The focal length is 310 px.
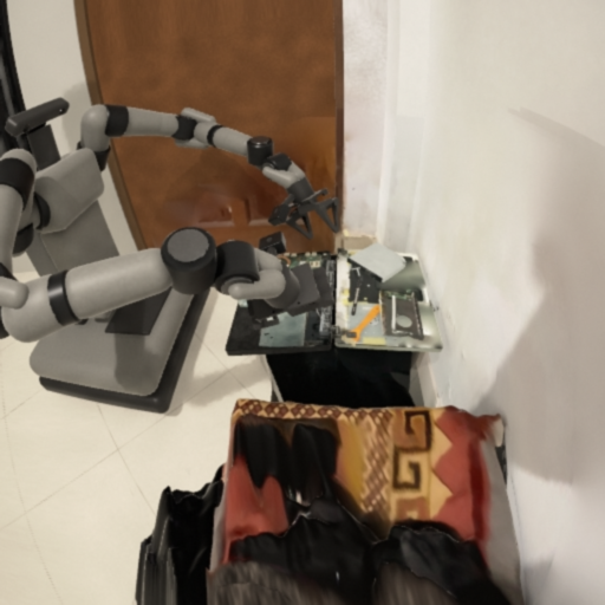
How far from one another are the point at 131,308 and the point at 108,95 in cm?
79.1

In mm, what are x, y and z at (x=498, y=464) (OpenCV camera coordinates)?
(274, 228, 340)

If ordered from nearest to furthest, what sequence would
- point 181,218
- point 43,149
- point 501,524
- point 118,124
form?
point 501,524 < point 43,149 < point 118,124 < point 181,218

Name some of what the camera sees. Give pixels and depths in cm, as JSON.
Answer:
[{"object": "drive tray", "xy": [395, 307], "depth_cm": 69.4}, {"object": "light grey optical drive", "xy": [381, 268], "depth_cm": 80.9}, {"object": "laptop cover", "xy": [404, 281], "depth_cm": 79.1}]

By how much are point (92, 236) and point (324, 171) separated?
762mm

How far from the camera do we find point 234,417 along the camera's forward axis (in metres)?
0.421

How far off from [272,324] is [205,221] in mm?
818

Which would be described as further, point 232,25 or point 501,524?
point 232,25

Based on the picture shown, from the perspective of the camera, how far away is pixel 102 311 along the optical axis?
0.306 metres

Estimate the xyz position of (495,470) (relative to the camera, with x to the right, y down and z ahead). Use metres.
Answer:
(0.271, 0.236, 0.338)

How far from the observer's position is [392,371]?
654 mm

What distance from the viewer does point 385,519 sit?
34.6 centimetres

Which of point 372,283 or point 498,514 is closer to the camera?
point 498,514

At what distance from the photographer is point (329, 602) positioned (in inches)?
10.56

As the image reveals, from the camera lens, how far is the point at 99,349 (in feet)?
2.242

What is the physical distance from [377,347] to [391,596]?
18.70 inches

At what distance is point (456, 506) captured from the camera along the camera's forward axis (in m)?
0.322

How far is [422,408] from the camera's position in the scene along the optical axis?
1.367 feet
